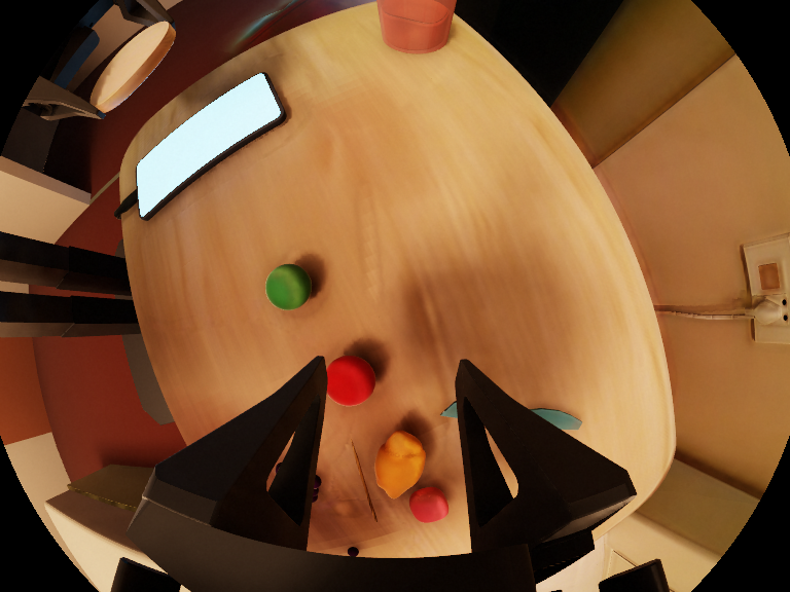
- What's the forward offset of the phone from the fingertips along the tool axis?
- 13.4 cm
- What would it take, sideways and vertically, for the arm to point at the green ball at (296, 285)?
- 5.3 cm to the left, 0.9 cm up
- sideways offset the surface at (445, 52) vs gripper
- 4.7 cm to the right
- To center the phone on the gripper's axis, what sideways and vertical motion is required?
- 16.7 cm to the left, 9.2 cm up
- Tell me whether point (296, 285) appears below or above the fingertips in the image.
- above
